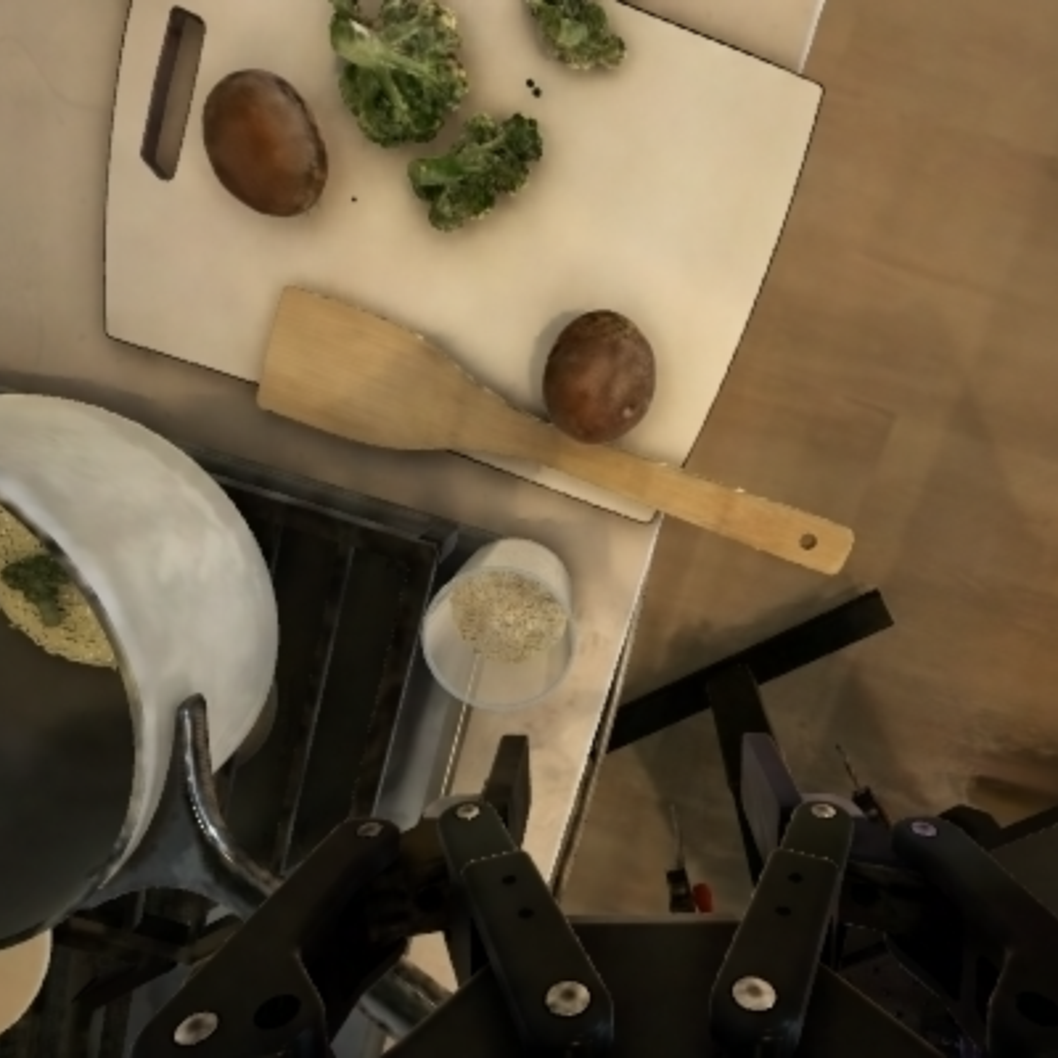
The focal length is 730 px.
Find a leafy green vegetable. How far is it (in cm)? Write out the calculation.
Pixel: (416, 43)
Edge pixels: (338, 79), (457, 57)
Apparent span = √((457 − 338)² + (79 − 57)²) = 121 px
True span ≈ 5.1 cm
Depth = focal length × true span ÷ apparent span = 730 × 5.1 ÷ 121 = 30.8 cm
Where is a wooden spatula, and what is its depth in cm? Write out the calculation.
Pixel: (392, 387)
Edge pixels: (269, 343), (848, 550)
Apparent span = √((848 − 269)² + (550 − 343)²) = 615 px
True span ≈ 29.6 cm
Depth = focal length × true span ÷ apparent span = 730 × 29.6 ÷ 615 = 35.1 cm
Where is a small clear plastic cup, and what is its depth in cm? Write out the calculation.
Pixel: (501, 683)
Edge pixels: (498, 539), (498, 711)
Apparent span = 711 − 539 = 172 px
True span ≈ 8.3 cm
Depth = focal length × true span ÷ apparent span = 730 × 8.3 ÷ 172 = 35.2 cm
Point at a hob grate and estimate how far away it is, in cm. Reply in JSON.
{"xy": [353, 530], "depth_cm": 33.9}
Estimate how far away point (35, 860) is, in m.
0.312
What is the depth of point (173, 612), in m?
0.261
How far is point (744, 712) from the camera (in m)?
1.139
